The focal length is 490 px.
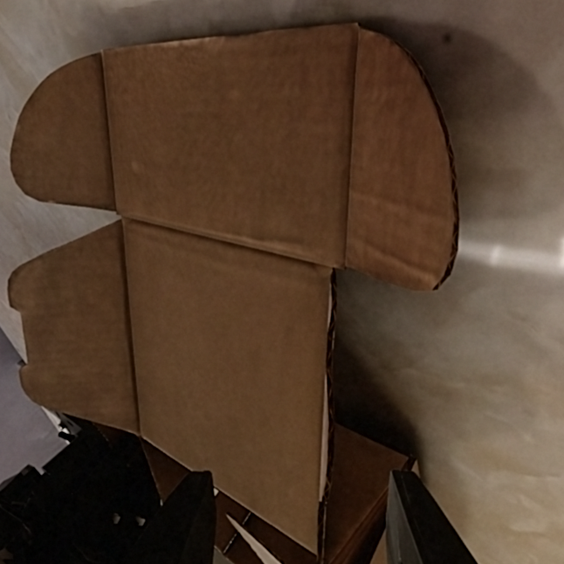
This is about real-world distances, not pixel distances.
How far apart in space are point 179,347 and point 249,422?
0.04 m

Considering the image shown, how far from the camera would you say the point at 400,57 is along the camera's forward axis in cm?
9.8

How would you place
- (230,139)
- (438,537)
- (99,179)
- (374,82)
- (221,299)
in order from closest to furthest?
(438,537) < (374,82) < (230,139) < (221,299) < (99,179)

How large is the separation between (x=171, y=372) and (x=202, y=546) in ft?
0.37

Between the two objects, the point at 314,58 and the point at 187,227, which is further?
the point at 187,227

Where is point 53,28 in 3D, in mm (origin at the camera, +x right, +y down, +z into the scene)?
(-97, -107, 209)

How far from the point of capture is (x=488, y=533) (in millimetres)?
219

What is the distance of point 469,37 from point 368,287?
0.09 metres

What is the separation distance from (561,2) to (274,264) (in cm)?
9.1

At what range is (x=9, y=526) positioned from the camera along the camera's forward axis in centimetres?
24.6

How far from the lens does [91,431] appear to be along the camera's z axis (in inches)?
24.12

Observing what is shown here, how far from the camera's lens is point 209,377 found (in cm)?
18.0

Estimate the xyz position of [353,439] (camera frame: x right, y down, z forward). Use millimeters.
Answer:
(31, 68, 214)

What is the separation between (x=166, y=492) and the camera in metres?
0.24

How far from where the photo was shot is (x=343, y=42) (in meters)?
0.11

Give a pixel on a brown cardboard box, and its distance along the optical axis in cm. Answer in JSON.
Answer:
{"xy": [231, 143], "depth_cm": 14.4}

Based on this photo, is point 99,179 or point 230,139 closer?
point 230,139

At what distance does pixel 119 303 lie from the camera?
0.20m
